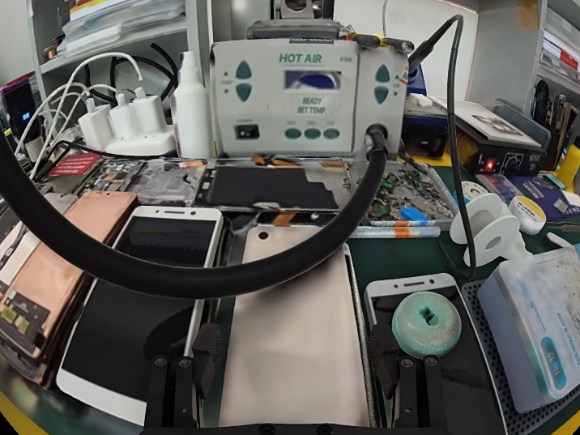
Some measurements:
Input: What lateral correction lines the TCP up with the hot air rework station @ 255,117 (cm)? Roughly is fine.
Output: Left 4 cm.
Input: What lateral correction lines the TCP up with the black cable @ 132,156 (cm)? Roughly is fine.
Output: Left 19 cm.
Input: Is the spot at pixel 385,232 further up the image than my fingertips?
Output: Yes.
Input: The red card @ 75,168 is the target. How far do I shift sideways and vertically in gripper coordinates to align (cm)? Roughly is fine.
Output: Left 29 cm / up 7 cm.
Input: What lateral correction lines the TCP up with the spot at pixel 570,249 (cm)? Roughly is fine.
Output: Right 24 cm.
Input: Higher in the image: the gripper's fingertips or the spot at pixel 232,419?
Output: The gripper's fingertips.
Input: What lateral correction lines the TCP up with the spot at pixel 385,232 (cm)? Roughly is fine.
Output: Right 7 cm.
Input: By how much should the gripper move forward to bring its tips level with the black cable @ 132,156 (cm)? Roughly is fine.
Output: About 17 cm.
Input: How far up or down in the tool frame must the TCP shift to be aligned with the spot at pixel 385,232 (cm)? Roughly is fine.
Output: Up 2 cm.
